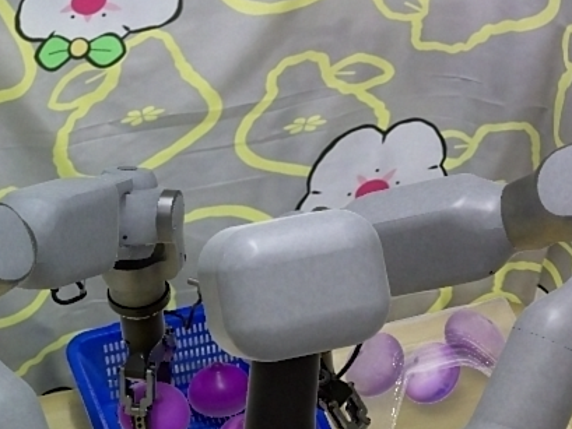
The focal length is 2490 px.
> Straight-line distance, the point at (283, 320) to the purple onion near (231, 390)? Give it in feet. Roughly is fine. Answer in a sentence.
The distance from the point at (283, 320) to the purple onion near (231, 390) is 3 ft.
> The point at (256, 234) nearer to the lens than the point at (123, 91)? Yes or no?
yes
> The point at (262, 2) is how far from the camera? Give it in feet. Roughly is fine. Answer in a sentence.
By my estimate, the point at (262, 2) is 9 ft from the camera.
